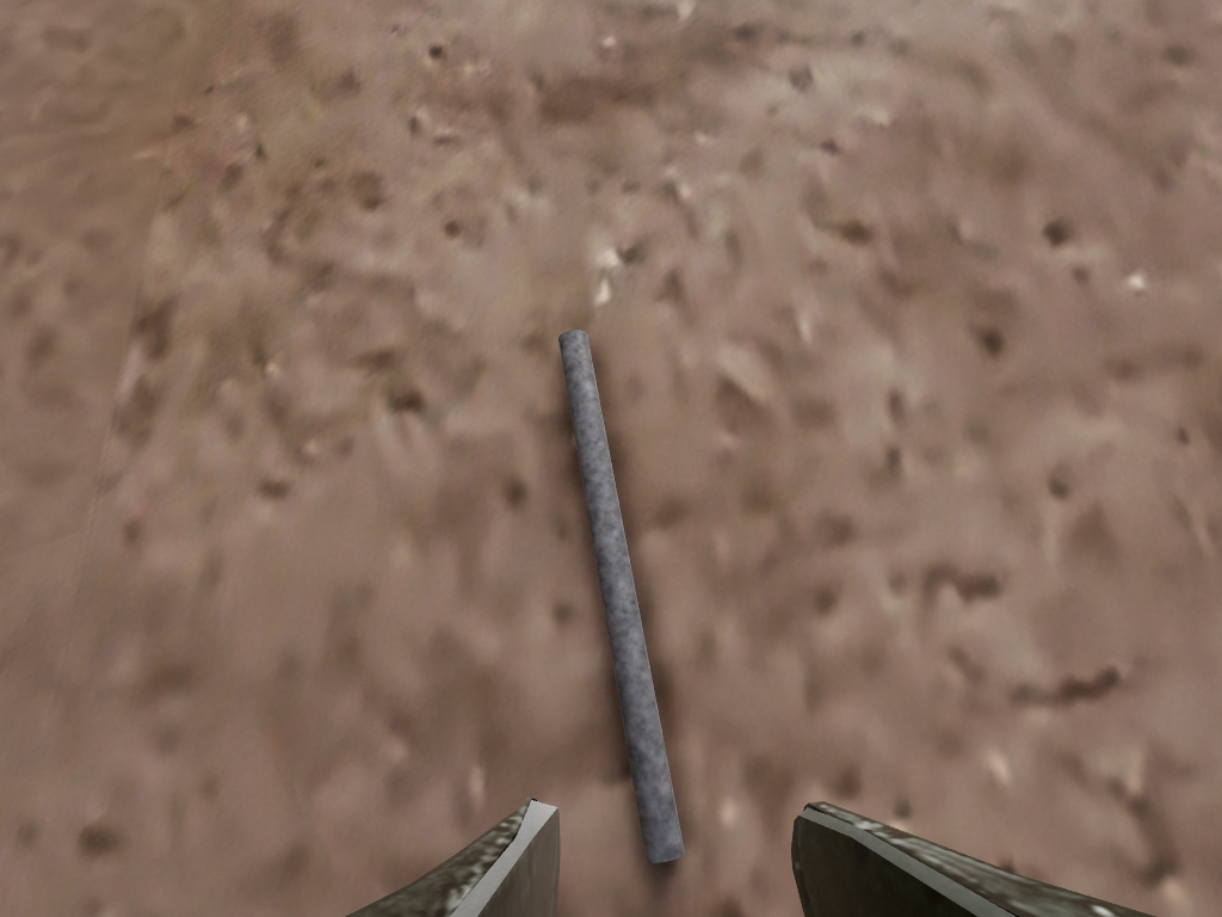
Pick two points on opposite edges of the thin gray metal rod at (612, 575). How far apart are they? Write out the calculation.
True span ≈ 15.1 cm
Edges: (567, 331), (666, 861)
Span in pixels = √((666 − 567)² + (861 − 331)²) = 539 px
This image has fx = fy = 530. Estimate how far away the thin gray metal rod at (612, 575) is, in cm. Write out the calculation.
Distance from the camera = focal length × true span ÷ span in pixels = 530 × 15.1 ÷ 539 = 14.8 cm
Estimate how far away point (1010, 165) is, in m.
0.209
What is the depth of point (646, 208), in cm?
20.5
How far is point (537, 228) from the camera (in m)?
0.202
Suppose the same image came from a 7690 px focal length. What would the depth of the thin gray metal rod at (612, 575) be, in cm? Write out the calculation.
Distance from the camera = focal length × true span ÷ span in pixels = 7690 × 15.1 ÷ 539 = 215.4 cm
